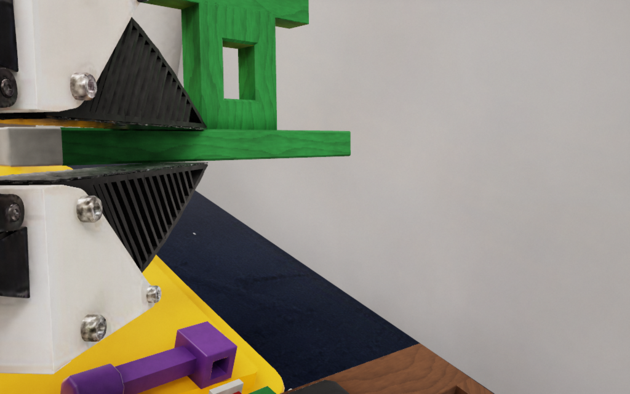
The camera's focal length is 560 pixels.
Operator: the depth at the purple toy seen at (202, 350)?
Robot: About 302 mm from the camera.
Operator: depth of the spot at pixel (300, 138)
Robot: Approximately 284 mm.
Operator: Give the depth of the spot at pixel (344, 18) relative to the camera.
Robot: About 783 mm from the camera.
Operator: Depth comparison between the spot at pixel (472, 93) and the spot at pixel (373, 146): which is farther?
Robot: The spot at pixel (373, 146) is further away.
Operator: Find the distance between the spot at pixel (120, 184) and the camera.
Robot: Close to 167 mm.
